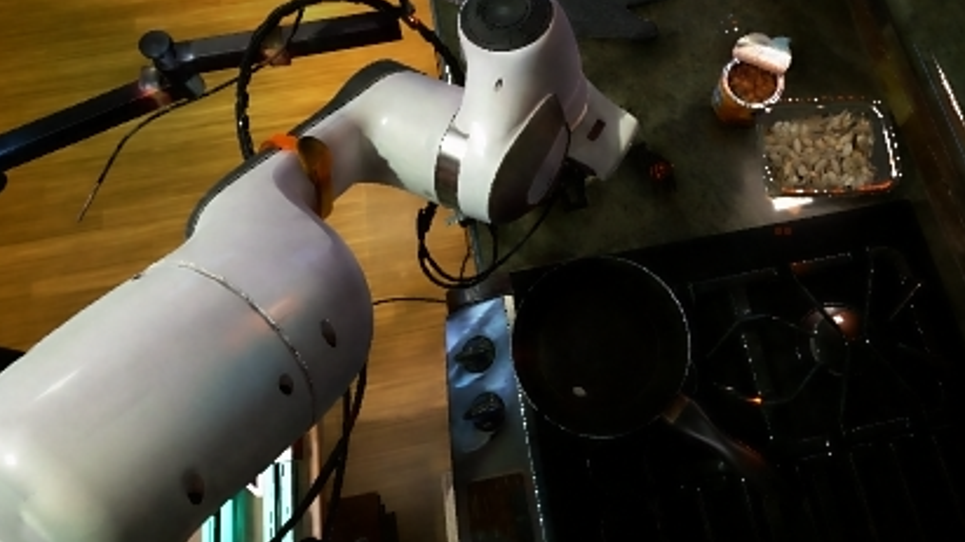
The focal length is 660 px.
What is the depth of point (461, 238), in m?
1.832
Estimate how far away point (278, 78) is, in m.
1.972
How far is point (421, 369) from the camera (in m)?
1.714
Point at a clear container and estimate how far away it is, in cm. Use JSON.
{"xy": [888, 144], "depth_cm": 86.4}
